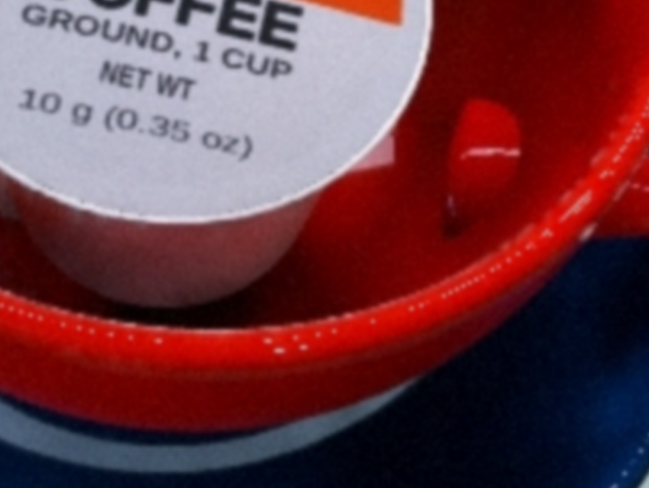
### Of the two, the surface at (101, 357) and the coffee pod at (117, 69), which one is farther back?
In this photo, of the surface at (101, 357) and the coffee pod at (117, 69), the more distant one is the coffee pod at (117, 69).

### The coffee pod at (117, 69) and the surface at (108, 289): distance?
Straight-line distance, the coffee pod at (117, 69) to the surface at (108, 289): 4.0 centimetres.

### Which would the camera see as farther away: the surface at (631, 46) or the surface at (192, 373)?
Out of the surface at (631, 46) and the surface at (192, 373), the one further from the camera is the surface at (631, 46).

